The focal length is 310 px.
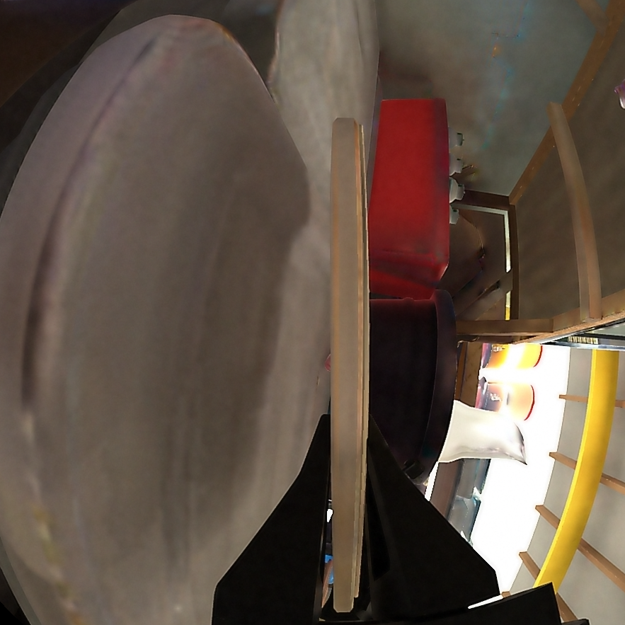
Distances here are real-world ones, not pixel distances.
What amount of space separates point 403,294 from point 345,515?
2.349ft

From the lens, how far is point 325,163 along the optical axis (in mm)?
251

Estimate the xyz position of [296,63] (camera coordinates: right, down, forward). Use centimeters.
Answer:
(-1.2, -15.2, 14.8)

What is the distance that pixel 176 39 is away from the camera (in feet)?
0.214

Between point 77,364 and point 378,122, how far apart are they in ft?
2.333

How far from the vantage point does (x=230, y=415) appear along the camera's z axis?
14.3 centimetres

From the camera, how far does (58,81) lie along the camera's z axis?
0.079 m

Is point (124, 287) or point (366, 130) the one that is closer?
point (124, 287)

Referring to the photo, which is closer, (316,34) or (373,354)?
(316,34)

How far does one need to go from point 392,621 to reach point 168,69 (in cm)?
16.3

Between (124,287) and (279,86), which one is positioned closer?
(124,287)

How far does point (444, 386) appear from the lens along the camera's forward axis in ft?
1.652

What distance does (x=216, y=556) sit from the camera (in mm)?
130

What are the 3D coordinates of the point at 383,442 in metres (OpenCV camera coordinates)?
(0.022, 0.042, 0.092)

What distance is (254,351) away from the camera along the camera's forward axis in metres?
0.163

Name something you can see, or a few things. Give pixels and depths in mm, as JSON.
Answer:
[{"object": "thin beige rectangular board", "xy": [357, 305], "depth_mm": 88}, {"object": "round black container", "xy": [446, 354], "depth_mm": 529}]

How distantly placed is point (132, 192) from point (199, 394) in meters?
0.079

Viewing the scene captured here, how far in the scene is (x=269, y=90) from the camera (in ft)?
0.506
